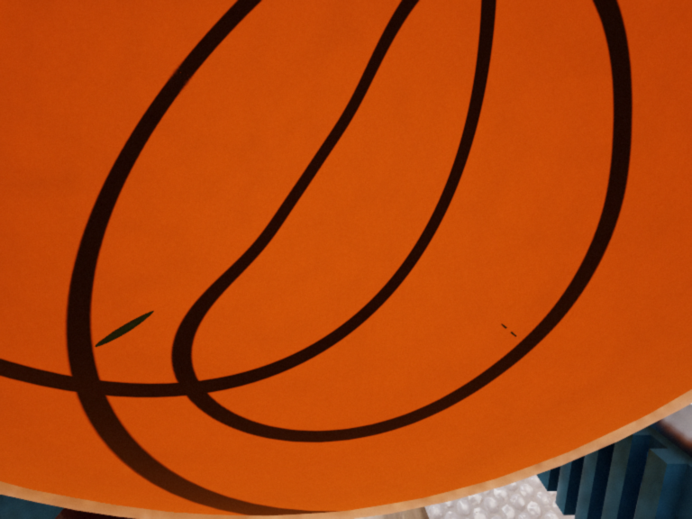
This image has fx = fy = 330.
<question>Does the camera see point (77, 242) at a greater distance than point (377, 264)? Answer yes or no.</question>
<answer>no</answer>
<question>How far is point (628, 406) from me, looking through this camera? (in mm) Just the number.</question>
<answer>27</answer>
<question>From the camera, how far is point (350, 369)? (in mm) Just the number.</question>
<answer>74</answer>
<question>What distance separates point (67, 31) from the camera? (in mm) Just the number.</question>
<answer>72</answer>
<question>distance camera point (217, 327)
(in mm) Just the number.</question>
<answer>80</answer>
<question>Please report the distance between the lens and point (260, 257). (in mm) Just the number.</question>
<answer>103</answer>
